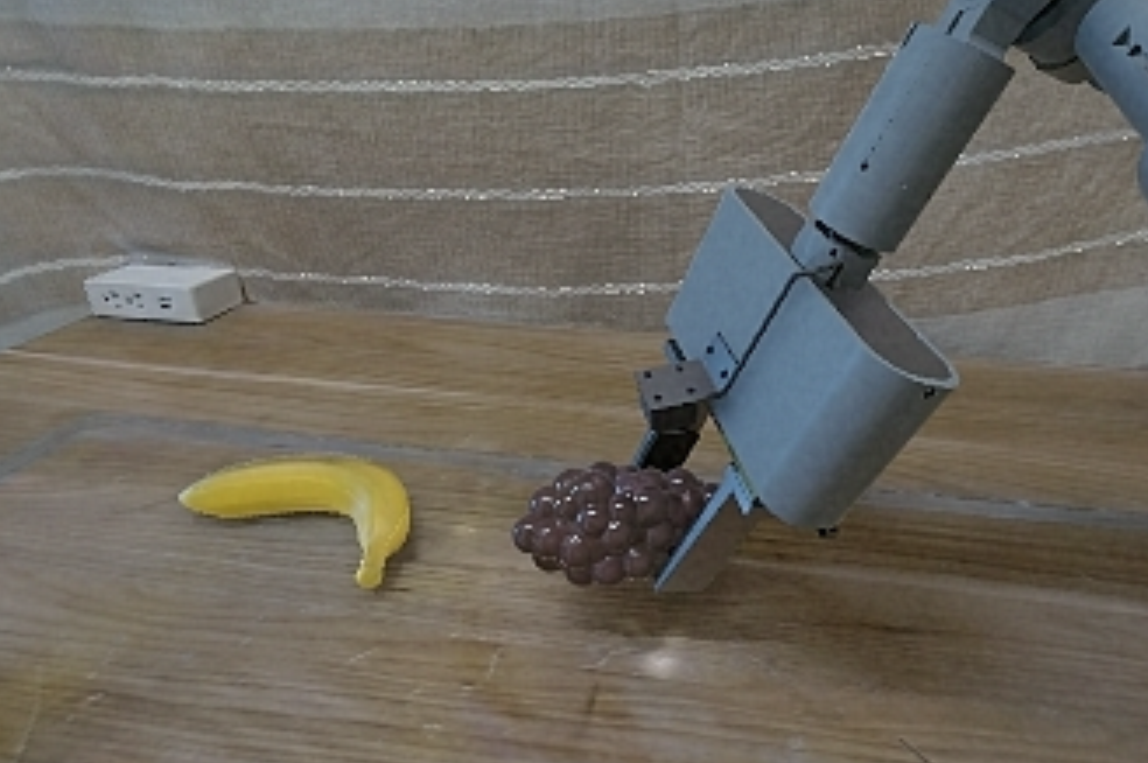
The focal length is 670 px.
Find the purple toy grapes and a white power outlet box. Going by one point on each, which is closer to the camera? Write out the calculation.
Purple toy grapes: at (572, 519), depth ≈ 34.5 cm
White power outlet box: at (197, 288), depth ≈ 75.5 cm
Compare the depths: 34.5 < 75.5
Answer: purple toy grapes
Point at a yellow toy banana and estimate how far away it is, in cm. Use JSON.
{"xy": [295, 484], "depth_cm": 45.2}
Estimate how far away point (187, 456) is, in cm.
53.2
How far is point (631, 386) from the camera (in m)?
0.64
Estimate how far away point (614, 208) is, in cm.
70.1
